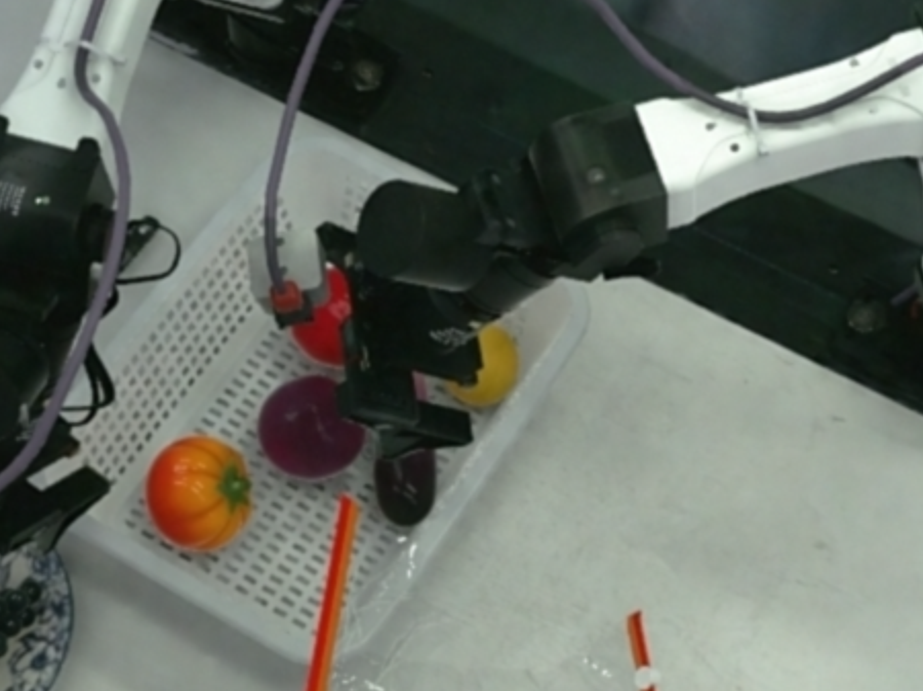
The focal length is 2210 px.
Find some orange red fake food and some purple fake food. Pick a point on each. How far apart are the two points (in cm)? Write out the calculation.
Orange red fake food: pixel (204, 480), depth ~ 152.6 cm
Purple fake food: pixel (284, 437), depth ~ 157.1 cm
Difference across the image ~ 5.4 cm
Depth difference = 157.1 - 152.6 = 4.5 cm
Distance = sqrt(difference across the image**2 + depth difference**2) = sqrt(5.4**2 + 4.5**2) = 7.0 cm
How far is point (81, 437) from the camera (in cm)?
152.0
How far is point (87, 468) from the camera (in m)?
1.394
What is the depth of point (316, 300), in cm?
131.6
